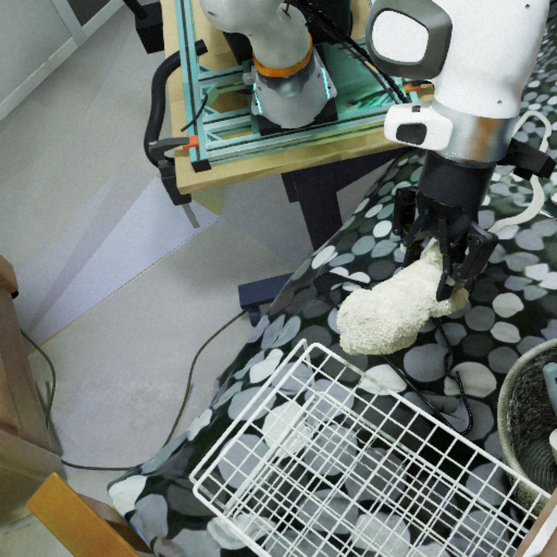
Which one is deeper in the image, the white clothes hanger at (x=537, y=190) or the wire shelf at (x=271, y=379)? the white clothes hanger
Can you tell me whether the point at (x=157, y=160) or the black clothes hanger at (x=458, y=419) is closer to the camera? the black clothes hanger at (x=458, y=419)
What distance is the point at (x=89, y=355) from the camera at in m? ~2.21 metres
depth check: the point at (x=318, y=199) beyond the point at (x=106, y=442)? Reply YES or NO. NO
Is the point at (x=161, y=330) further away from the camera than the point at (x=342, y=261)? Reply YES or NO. YES
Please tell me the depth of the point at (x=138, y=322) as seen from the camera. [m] ~2.24 metres
